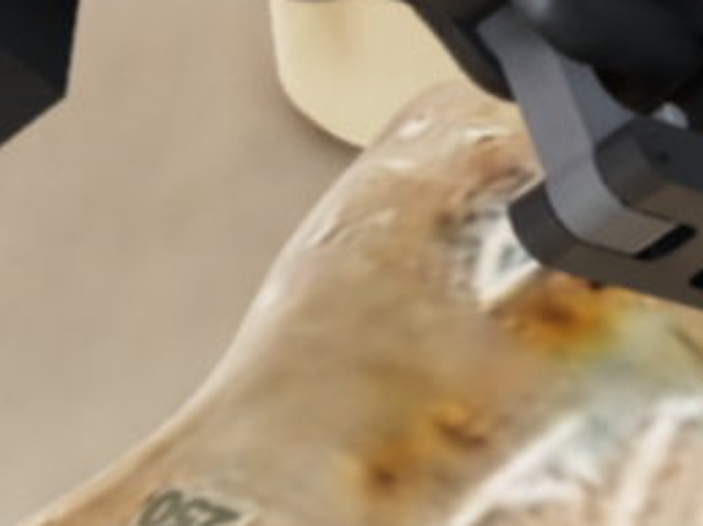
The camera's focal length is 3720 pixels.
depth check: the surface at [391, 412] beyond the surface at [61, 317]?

no

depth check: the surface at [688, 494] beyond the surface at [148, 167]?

no

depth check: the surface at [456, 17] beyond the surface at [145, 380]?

no

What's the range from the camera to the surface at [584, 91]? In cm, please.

54.3 centimeters

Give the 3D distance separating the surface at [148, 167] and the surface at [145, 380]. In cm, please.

6.7 centimeters

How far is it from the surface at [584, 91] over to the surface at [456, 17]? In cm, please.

2.2 centimeters

